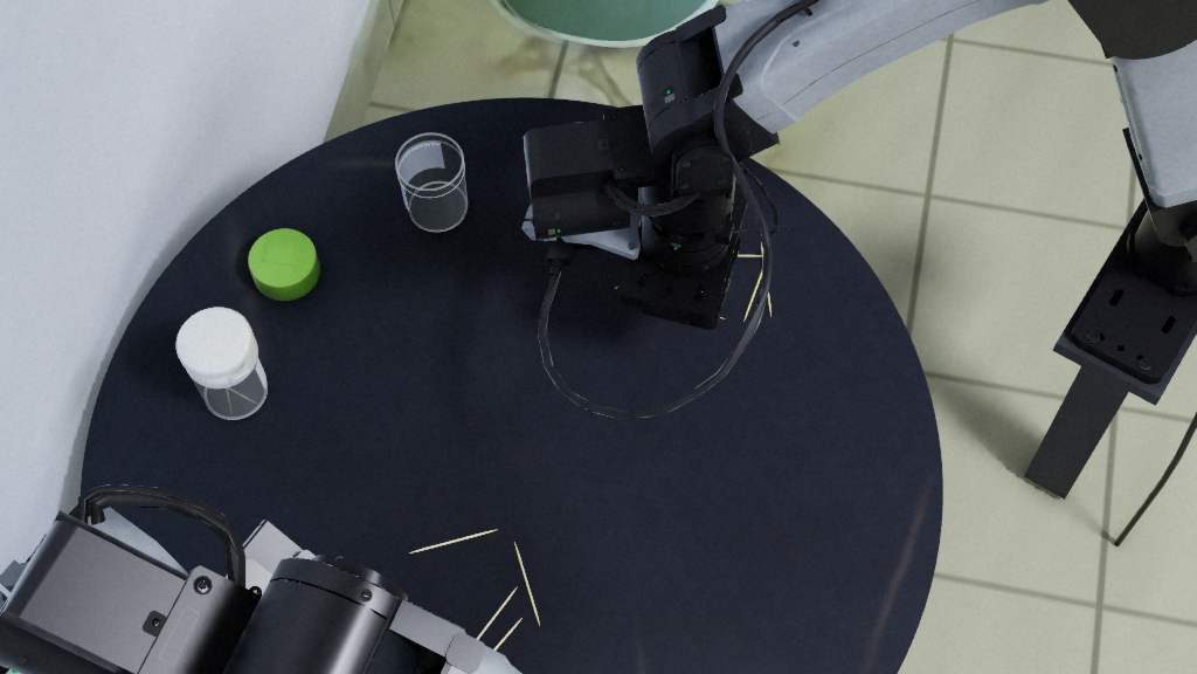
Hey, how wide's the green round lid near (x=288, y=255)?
Looks like 0.05m.

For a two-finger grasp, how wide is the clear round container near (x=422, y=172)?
I'd estimate 0.05m.

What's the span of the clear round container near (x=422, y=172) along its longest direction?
close to 0.07m

